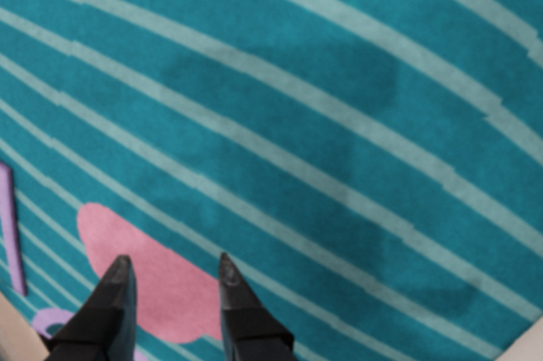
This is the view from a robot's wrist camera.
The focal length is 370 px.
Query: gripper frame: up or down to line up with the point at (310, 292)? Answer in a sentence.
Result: It's down.
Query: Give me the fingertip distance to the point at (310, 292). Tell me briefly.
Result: Around 6.7 centimetres, I'd say.
